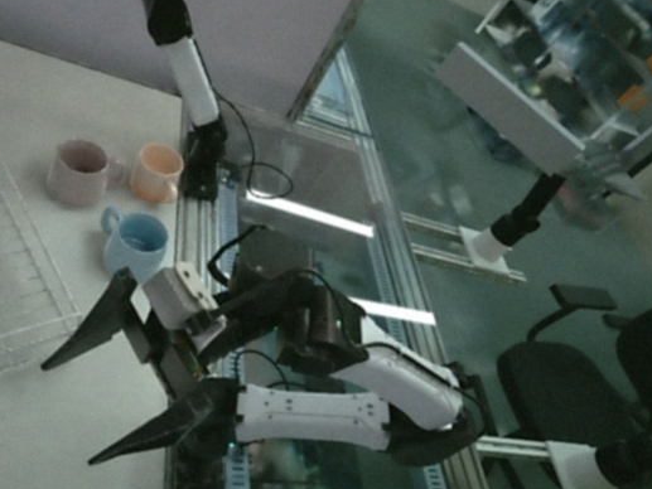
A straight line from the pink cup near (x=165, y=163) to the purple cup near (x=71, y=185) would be 21.1 cm long.
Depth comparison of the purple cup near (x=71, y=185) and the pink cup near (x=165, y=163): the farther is the pink cup.
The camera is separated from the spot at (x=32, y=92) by 104.2 cm.
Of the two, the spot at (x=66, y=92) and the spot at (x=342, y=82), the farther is the spot at (x=342, y=82).
